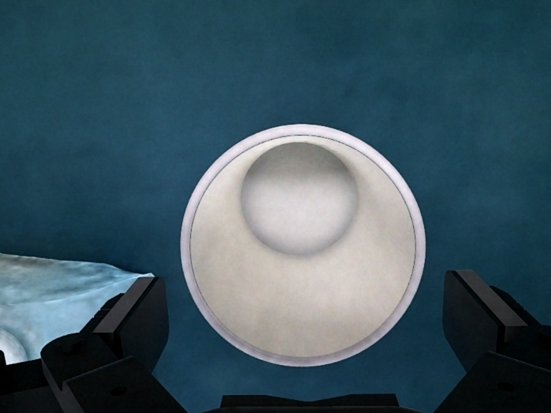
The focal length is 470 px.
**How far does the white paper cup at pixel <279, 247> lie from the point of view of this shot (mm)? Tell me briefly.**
218 mm.

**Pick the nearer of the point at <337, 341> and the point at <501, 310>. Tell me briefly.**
It's the point at <501, 310>.

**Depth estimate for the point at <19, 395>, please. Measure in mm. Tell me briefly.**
It's roughly 94 mm from the lens.

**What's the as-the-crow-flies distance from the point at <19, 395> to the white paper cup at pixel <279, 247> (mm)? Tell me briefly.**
Just about 136 mm.

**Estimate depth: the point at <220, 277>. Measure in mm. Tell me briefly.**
Roughly 164 mm from the viewpoint.

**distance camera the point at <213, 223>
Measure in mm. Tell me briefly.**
Around 168 mm.

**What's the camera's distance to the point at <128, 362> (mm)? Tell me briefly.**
Looks like 84 mm.

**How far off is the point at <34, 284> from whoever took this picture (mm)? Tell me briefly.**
Roughly 207 mm from the viewpoint.

